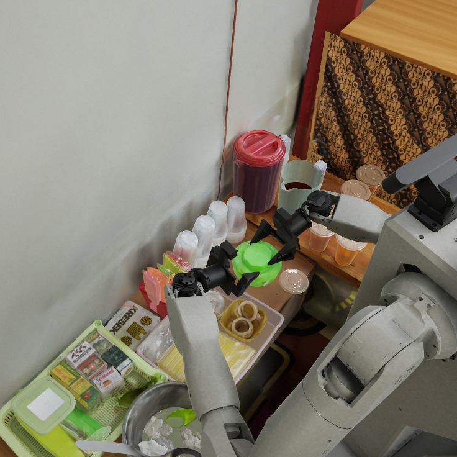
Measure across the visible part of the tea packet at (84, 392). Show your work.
True size ~ 8.7 cm
Edges: (73, 381), (95, 403)
Size in the image = sqrt((95 - 73)**2 + (403 - 381)**2) = 31 px
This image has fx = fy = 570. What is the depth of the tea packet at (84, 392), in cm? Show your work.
Distance = focal length * true size / size in the image = 570 * 8.7 / 31 = 160.0 cm
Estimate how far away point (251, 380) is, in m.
1.950
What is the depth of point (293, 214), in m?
1.587
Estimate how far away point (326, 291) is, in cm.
217.5
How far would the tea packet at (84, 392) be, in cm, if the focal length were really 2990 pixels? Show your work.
Distance = focal length * true size / size in the image = 2990 * 8.7 / 31 = 839.1 cm
